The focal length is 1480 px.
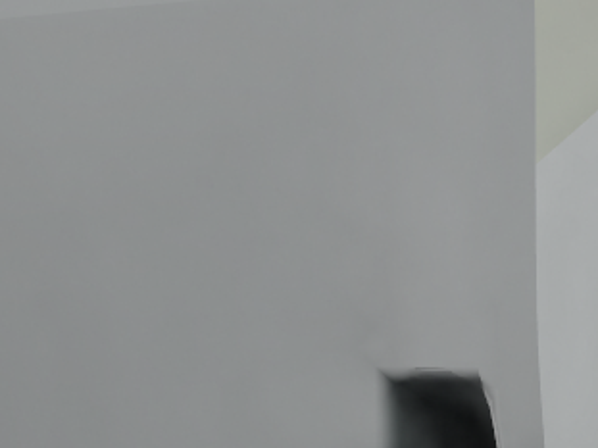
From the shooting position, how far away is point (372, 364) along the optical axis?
10.3 centimetres

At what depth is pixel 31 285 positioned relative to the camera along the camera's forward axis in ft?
0.37

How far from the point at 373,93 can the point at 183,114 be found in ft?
0.05

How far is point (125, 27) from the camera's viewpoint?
113mm

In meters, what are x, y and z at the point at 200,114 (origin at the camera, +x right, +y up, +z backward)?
(-0.007, 0.008, -0.109)

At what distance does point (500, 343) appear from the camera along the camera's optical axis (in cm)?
9.7

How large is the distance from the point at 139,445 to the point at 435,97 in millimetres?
33

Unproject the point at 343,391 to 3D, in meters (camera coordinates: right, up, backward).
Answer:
(0.003, -0.012, -0.103)

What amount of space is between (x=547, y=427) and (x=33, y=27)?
27.3 centimetres

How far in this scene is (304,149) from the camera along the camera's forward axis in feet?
0.35

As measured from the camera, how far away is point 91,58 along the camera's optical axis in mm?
114

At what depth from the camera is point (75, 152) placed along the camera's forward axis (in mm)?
113

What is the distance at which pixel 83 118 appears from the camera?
0.370 ft

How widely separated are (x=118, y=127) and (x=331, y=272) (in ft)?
0.07

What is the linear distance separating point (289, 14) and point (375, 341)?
0.03 m

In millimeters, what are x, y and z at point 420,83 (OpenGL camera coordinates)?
(8, 10, -103)

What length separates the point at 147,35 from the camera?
0.11 m
